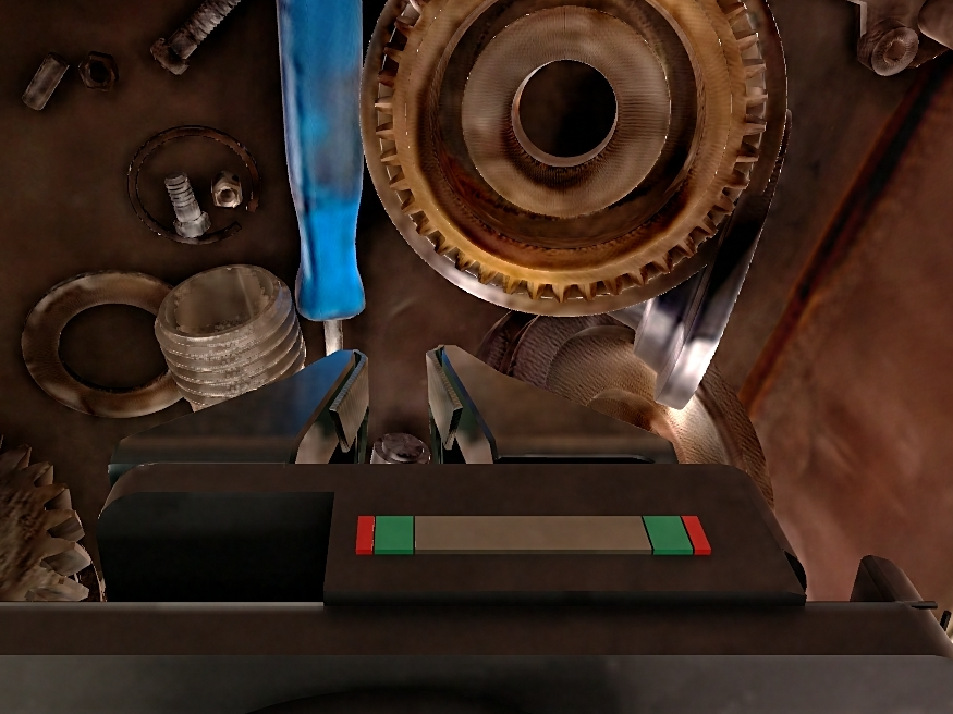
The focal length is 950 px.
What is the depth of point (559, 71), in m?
0.243
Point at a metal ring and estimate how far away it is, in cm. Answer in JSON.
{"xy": [44, 353], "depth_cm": 25.9}
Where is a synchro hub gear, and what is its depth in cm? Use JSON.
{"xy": [677, 165], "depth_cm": 21.2}
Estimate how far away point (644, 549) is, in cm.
8.9
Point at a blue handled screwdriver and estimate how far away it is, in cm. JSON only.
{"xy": [325, 157], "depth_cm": 22.4}
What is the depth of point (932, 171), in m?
0.268
